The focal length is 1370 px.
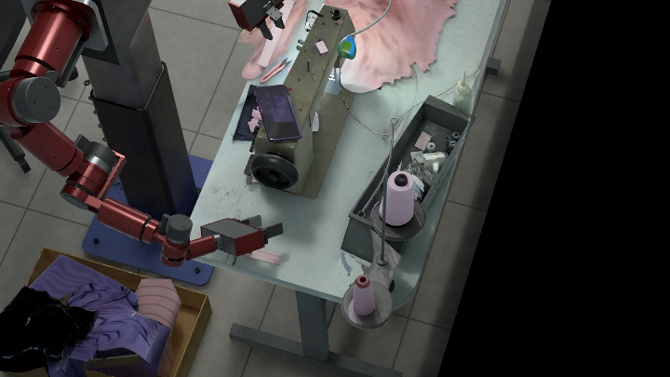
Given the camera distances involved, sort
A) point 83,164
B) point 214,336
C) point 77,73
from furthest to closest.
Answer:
point 77,73 → point 214,336 → point 83,164

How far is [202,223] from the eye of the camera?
11.355 ft

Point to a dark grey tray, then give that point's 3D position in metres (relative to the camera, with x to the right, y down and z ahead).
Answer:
(445, 116), at (0.284, -0.184, 3.532)

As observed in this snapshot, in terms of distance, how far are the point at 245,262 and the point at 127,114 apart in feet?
1.802

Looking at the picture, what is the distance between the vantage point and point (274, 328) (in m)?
4.141

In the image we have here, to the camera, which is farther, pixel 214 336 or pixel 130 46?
pixel 214 336

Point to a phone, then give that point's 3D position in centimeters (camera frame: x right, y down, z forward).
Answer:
(278, 95), at (-13.6, -22.4, 330.5)

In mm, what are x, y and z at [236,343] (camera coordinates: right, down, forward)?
(-295, 467, 4120)

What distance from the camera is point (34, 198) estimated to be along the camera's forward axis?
437.0 cm

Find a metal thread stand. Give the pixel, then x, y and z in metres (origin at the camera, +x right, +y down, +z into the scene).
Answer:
(380, 279), at (0.107, 0.217, 3.260)

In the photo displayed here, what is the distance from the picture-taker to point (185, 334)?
413.4 centimetres

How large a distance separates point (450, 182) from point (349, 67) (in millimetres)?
830

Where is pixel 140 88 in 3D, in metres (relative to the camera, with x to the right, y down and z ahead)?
(-0.501, -0.256, 3.528)

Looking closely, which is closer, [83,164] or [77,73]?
[83,164]

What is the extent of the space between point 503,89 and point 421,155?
1.079m

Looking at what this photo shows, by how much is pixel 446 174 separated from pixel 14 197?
156.8 cm

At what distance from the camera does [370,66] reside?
11.973ft

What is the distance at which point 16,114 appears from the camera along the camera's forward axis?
2.957 metres

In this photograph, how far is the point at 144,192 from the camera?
13.236 feet

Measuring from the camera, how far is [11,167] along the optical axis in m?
4.427

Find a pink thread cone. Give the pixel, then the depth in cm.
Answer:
[363, 302], 314.6 cm

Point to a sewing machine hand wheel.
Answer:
(283,169)
